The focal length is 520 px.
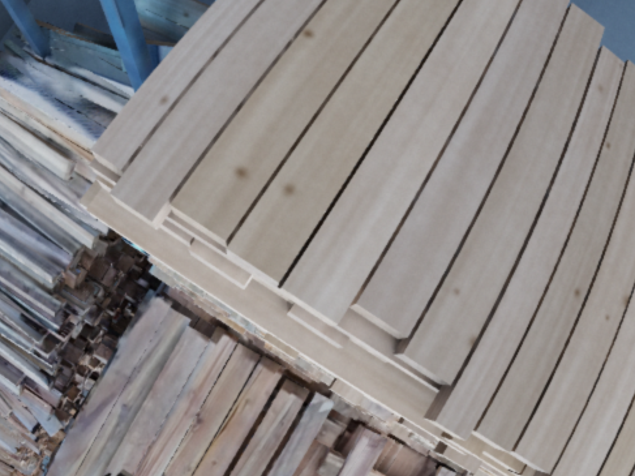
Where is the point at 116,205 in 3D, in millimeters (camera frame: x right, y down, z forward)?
(-220, -37, 540)

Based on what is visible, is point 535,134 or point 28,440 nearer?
point 535,134

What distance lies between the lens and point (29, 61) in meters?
1.236

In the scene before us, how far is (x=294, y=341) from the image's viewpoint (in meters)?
0.536

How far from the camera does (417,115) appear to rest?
1.698 feet

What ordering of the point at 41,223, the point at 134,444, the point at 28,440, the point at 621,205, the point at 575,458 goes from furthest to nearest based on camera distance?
the point at 28,440 → the point at 41,223 → the point at 134,444 → the point at 621,205 → the point at 575,458

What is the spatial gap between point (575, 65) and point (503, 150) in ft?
0.592

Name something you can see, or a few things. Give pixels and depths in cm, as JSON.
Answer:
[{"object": "wooden slat", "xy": [357, 462], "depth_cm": 98.6}]

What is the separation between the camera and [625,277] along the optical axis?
515 mm

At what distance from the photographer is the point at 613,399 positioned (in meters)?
0.483

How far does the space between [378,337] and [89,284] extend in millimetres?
1031

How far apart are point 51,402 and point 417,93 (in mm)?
1260

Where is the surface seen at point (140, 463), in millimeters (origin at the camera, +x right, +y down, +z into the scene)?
(-360, 469, 961)

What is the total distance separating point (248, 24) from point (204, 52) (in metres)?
0.059

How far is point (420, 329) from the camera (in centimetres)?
46.8

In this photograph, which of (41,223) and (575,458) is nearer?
(575,458)

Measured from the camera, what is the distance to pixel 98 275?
4.258 ft

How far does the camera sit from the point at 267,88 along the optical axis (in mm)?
502
